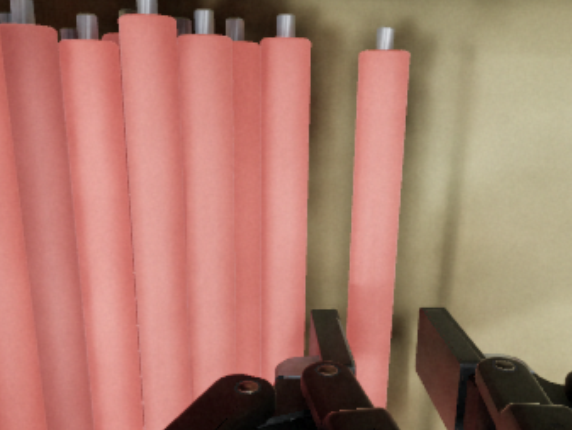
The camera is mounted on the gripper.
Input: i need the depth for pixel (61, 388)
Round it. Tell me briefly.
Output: Relative to the camera, pixel (61, 388) sits at a depth of 0.15 metres.
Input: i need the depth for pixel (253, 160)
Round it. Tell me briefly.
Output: Relative to the camera, pixel (253, 160) sits at a depth of 0.16 metres.
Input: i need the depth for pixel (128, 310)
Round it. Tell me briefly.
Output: Relative to the camera, pixel (128, 310) sits at a depth of 0.16 metres.
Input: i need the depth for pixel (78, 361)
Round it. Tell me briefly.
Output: Relative to the camera, pixel (78, 361) sits at a depth of 0.15 metres.
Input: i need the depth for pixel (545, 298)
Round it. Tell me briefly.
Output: Relative to the camera, pixel (545, 298) sits at a depth of 0.19 metres.
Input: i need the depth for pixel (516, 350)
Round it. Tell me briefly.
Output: Relative to the camera, pixel (516, 350) sits at a depth of 0.19 metres.
